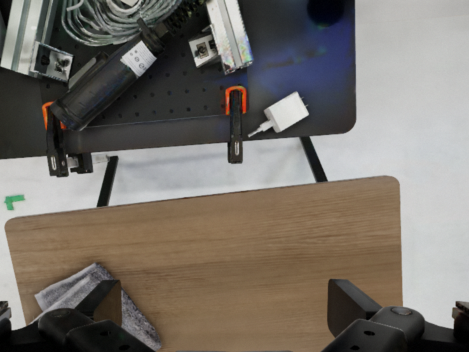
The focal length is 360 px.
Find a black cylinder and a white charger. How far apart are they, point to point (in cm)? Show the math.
Black cylinder: pixel (69, 110), depth ≈ 48.7 cm
White charger: pixel (280, 111), depth ≈ 50.4 cm
Offset in the image plane ≈ 28.7 cm
Depth offset = 50.4 - 48.7 = 1.7 cm
Straight-line distance = sqrt(offset in the image plane^2 + depth offset^2) = sqrt(28.7^2 + 1.7^2) = 28.8 cm
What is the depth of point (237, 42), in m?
0.468
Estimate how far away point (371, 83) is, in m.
1.198
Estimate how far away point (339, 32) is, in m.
0.512
